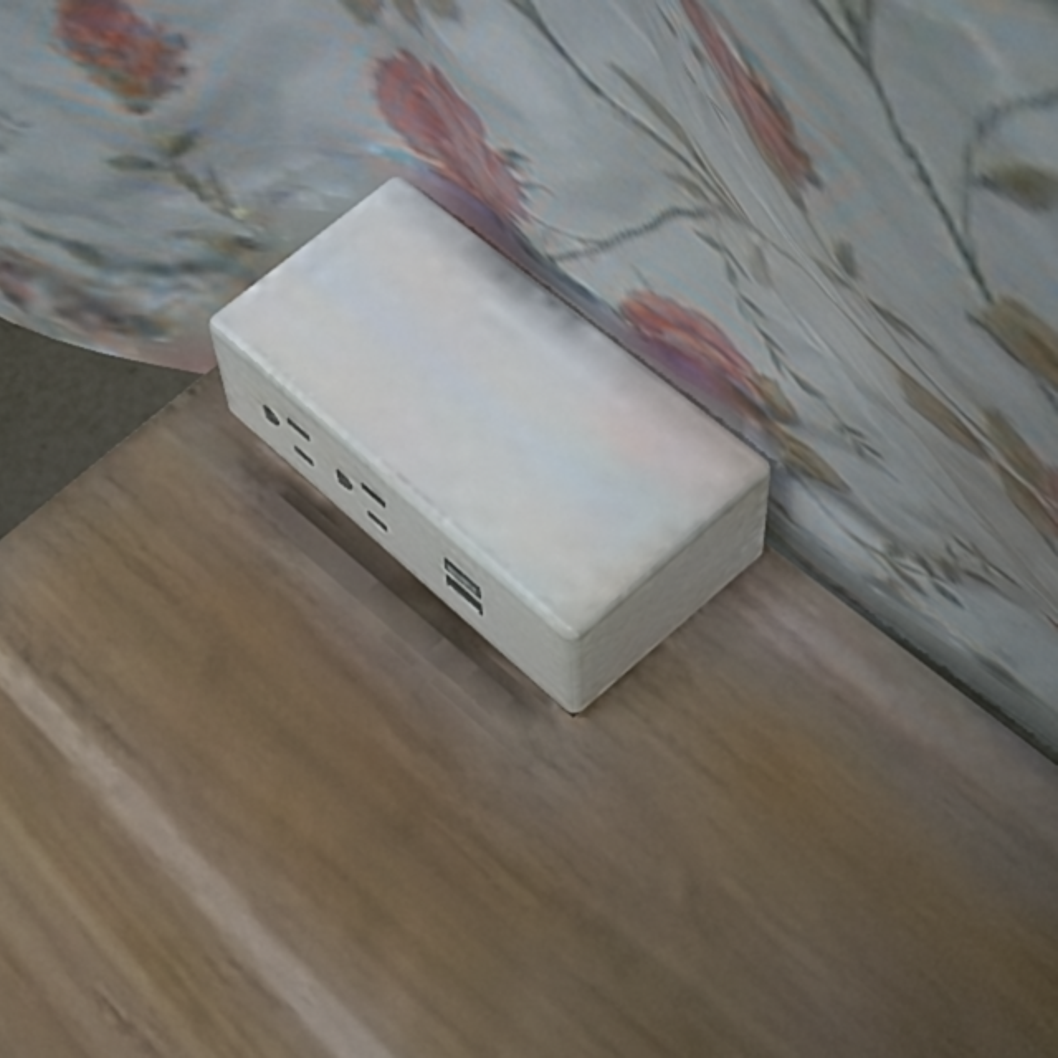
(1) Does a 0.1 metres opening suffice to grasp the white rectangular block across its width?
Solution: Yes
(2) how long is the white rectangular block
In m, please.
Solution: Approximately 0.144 metres
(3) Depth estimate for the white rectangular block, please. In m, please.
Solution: Approximately 0.588 metres
